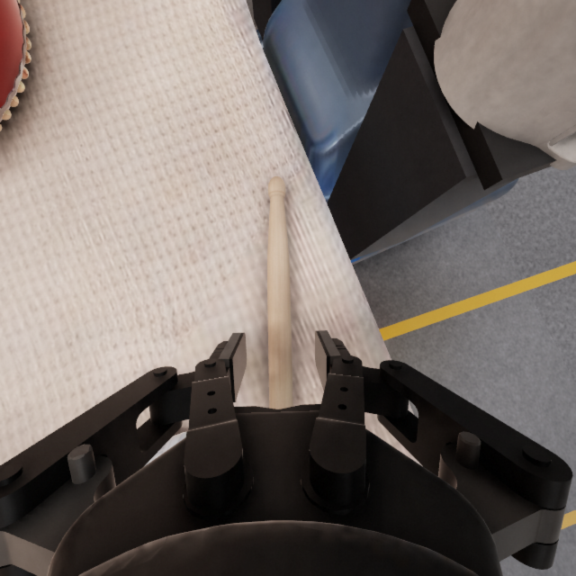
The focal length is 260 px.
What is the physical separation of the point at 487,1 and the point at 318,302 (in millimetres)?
224

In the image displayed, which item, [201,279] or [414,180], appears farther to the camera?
[414,180]

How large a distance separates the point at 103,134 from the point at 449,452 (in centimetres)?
28.7

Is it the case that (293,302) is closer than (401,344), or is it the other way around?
(293,302)

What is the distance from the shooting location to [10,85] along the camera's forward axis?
190 mm

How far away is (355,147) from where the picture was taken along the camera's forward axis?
14.75 inches

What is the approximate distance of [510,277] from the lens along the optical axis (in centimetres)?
97.2

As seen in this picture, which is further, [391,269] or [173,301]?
[391,269]

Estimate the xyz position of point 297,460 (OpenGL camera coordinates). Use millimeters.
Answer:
(2, -42, -64)

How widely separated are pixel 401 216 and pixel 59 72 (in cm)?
35.5

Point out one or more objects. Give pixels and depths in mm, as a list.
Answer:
- wooden drumstick (277, 190): 192 mm

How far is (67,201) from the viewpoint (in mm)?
202

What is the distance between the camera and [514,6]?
0.154 metres

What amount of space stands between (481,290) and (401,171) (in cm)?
90.4

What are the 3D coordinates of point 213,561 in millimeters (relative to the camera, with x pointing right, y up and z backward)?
(-6, -23, -22)

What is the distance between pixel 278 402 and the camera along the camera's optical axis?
0.179 metres

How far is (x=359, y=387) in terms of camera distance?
83 millimetres

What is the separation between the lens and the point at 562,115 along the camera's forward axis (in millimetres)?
175
